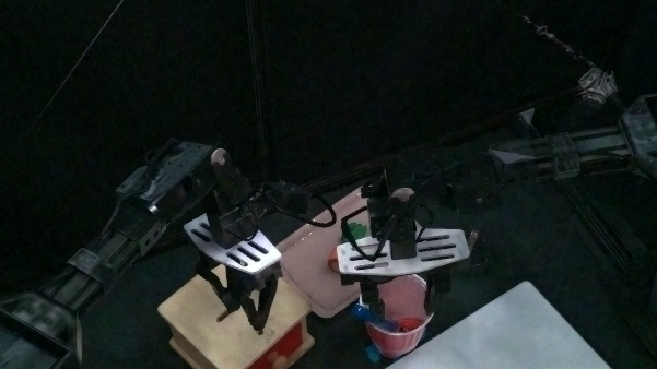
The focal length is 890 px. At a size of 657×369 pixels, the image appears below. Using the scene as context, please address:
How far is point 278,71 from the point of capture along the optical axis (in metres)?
1.212

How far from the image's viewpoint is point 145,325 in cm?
129.1

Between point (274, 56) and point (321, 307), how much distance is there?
14.52 inches

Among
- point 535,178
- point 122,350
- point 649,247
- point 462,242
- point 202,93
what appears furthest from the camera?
point 649,247

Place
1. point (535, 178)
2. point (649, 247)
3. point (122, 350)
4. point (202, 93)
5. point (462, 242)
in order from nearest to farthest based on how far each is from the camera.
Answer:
point (535, 178)
point (462, 242)
point (202, 93)
point (122, 350)
point (649, 247)

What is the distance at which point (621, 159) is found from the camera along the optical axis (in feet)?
3.076

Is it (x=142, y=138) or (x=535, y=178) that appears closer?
(x=535, y=178)

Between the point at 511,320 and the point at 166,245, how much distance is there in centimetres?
52.3

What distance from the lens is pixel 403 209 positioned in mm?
879

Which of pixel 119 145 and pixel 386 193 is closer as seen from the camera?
pixel 386 193

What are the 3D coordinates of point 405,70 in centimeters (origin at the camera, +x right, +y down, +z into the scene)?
(11.3, -16.8, 132.5)

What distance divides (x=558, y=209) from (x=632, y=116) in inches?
18.77

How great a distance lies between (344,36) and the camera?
1217 mm

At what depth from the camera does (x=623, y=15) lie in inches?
55.42

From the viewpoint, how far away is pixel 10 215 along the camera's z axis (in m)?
1.199

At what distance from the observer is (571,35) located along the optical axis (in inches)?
56.55

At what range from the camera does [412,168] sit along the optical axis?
93.3 centimetres

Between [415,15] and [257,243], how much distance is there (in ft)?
1.411

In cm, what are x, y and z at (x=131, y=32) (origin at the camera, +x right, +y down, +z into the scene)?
(-23.3, -18.0, 105.6)

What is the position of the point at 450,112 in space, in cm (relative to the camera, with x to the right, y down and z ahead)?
(19.8, -11.6, 145.6)

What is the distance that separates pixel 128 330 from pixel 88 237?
14.9 cm

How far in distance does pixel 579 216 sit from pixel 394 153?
307 mm

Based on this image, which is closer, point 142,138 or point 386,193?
point 386,193
